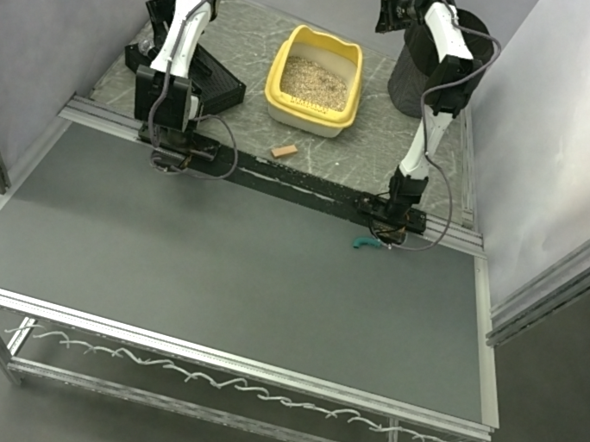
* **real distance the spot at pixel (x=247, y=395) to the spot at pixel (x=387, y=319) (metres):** 0.81
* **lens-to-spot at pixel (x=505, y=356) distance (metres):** 2.06
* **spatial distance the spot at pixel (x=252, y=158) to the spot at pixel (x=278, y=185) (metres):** 0.11
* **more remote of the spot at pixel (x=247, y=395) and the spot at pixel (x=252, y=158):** spot at pixel (x=247, y=395)
